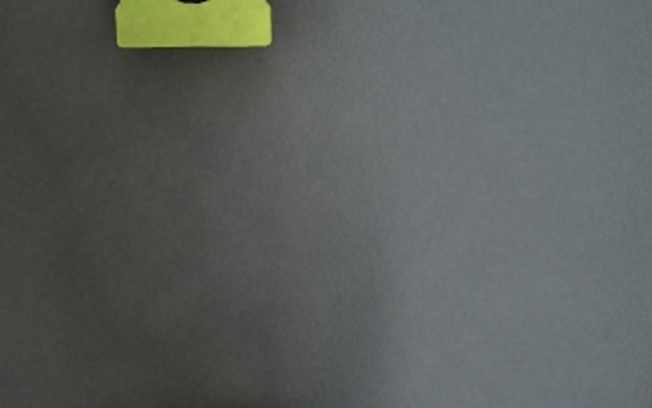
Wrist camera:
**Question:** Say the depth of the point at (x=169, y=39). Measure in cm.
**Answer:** 14.5

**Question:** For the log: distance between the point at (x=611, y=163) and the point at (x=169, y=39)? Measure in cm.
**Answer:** 8.3

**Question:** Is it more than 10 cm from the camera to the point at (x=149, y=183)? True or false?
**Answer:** true

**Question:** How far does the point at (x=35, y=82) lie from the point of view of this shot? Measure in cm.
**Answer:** 15.6

